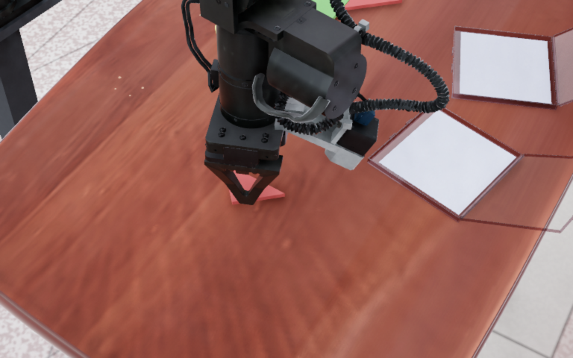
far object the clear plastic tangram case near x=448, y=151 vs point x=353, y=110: clear plastic tangram case near x=448, y=151
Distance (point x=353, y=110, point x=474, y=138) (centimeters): 22.7
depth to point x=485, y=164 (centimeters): 94.0
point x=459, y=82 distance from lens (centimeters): 101.6
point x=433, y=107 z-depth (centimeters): 73.8
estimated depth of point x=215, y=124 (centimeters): 80.3
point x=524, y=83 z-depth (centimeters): 101.8
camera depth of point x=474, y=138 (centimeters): 96.3
